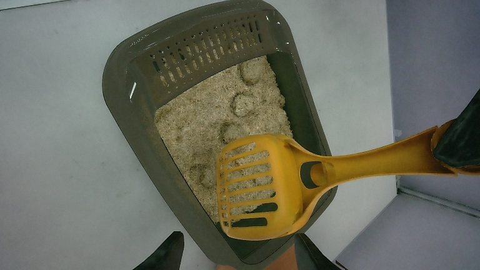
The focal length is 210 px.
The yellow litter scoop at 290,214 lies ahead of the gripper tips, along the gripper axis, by 0.040 metres.
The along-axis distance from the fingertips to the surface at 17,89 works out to 0.101 metres.
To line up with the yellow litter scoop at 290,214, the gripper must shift right.
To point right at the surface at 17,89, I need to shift 0.239 metres left and 0.121 metres up.
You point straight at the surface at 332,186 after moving 0.074 metres right and 0.035 metres up.
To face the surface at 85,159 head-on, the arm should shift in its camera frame up.
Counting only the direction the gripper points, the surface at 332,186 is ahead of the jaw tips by 0.032 metres.
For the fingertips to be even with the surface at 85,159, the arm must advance 0.138 metres.
